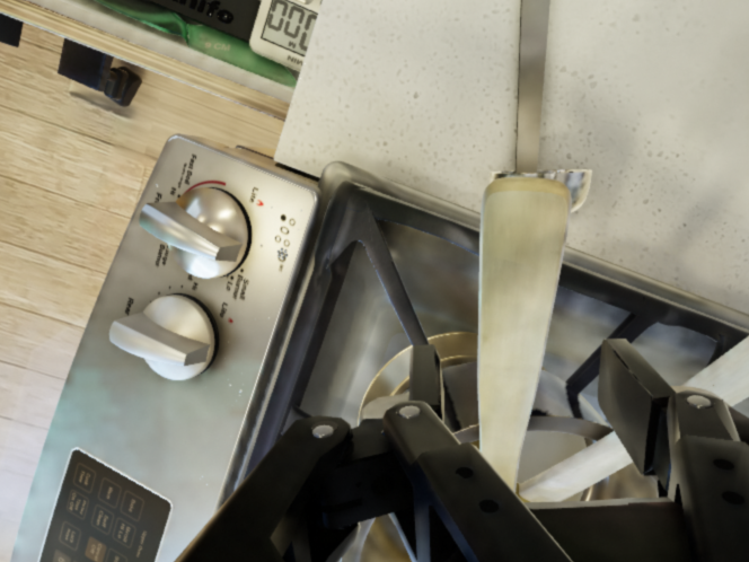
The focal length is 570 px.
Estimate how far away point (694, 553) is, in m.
0.08
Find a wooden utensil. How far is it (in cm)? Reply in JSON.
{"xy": [509, 356], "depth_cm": 19.7}
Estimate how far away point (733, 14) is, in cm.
34.0
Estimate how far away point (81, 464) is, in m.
0.40
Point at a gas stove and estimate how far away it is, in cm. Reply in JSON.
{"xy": [346, 221], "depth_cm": 31.4}
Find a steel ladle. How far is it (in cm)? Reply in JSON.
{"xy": [530, 15], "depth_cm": 33.0}
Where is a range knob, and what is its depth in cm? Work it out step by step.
Location: (173, 326)
Endpoints: (142, 312), (214, 360)
Size in the image = √((214 - 142)² + (360 - 312)²) = 87 px
Actual size ≈ 5.3 cm
Distance = focal length · actual size / size in the image = 570 · 5.3 / 87 = 34.7 cm
